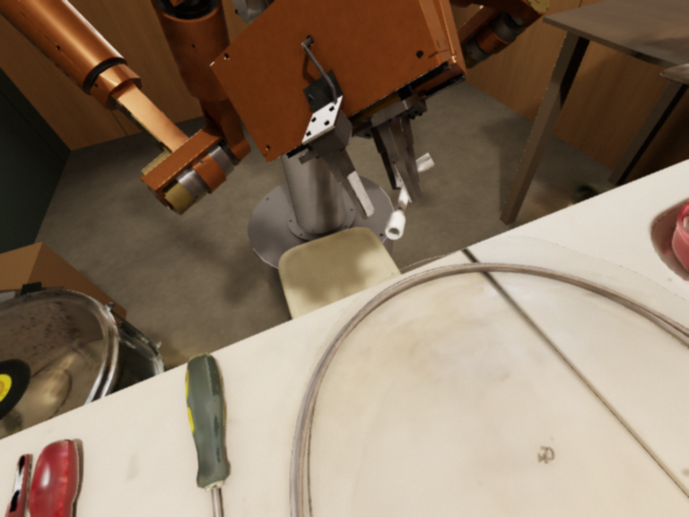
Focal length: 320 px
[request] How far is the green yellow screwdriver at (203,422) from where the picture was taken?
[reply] Approximately 28 centimetres.
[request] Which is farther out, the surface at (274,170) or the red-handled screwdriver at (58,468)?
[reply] The more distant is the surface at (274,170).
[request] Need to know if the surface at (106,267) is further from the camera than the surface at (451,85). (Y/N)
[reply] Y
